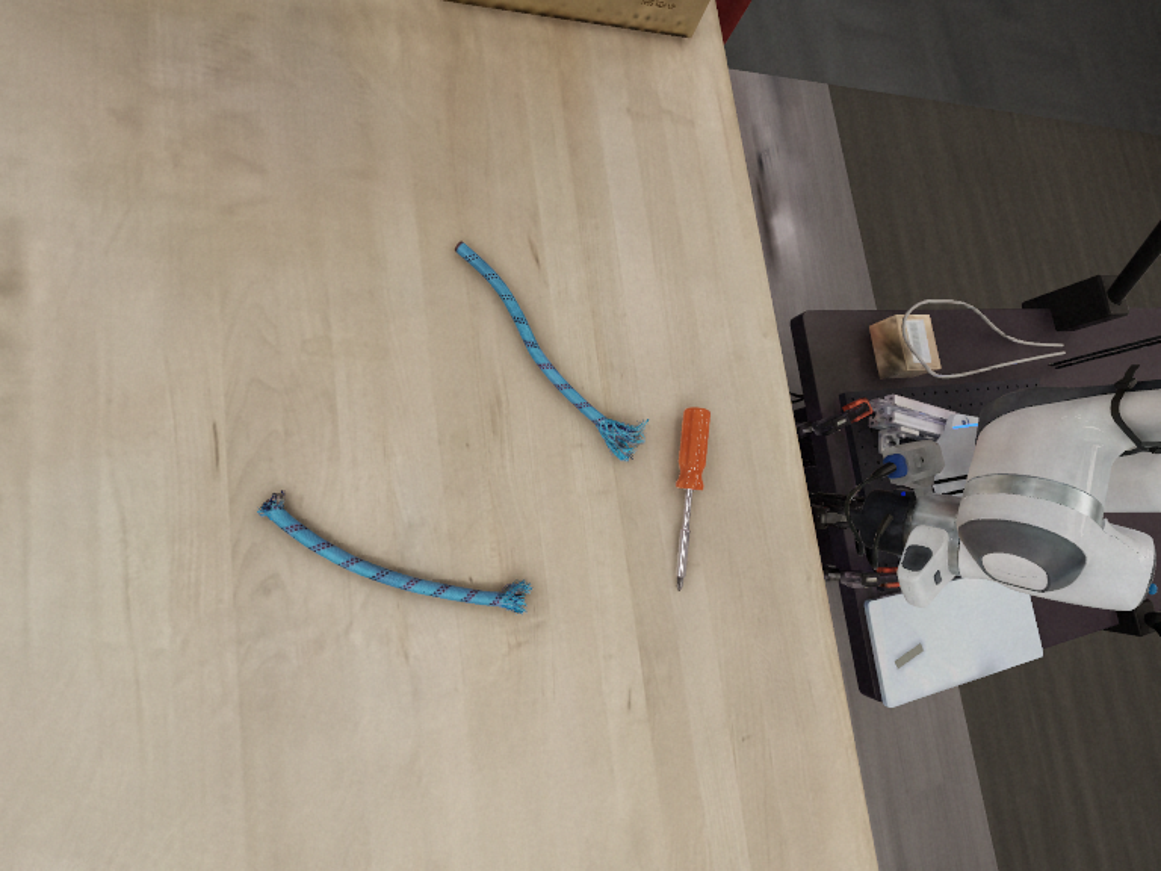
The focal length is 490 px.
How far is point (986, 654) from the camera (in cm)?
76.7
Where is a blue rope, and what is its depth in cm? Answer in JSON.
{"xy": [274, 504], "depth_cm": 40.3}
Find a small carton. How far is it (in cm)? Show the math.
Position in the image: (894, 360)
Endpoints: (880, 320), (904, 377)
Apparent span = √((904 − 880)² + (377 − 320)²) = 62 px
Actual span ≈ 9.9 cm
Distance from the camera = focal length × actual span / apparent span = 490 × 9.9 / 62 = 78.2 cm
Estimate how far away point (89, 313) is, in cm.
39.9
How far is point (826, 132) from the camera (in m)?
1.877
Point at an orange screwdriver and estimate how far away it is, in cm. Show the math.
Position in the image: (694, 422)
Endpoints: (679, 591), (697, 407)
Apparent span = √((697 − 679)² + (591 − 407)²) = 185 px
Actual span ≈ 18.9 cm
Distance from the camera = focal length × actual span / apparent span = 490 × 18.9 / 185 = 50.1 cm
